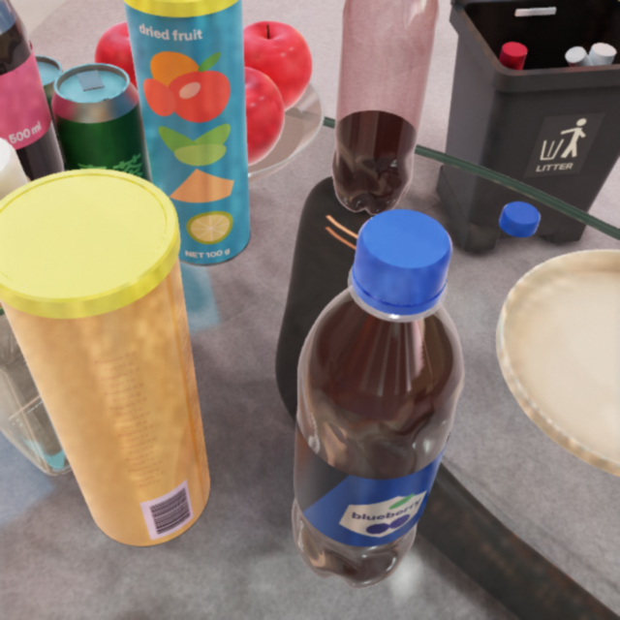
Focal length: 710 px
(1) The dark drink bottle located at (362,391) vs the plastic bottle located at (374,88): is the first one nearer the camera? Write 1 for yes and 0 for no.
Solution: 1
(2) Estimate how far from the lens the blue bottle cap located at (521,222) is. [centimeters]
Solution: That's 55.3 cm.
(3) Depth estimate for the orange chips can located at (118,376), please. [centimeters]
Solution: Its depth is about 27.1 cm.
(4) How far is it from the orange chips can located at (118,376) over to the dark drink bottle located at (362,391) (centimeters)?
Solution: That's roughly 9.5 cm.
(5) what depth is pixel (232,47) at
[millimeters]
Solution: It's about 414 mm away.
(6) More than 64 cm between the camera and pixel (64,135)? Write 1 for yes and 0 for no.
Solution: 0
